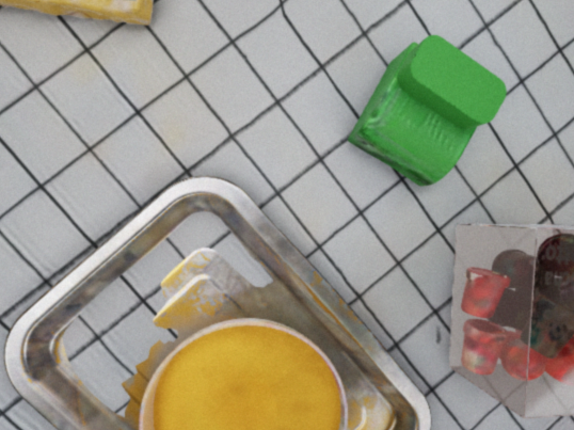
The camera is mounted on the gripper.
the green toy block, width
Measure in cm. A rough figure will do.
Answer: Approximately 7 cm.
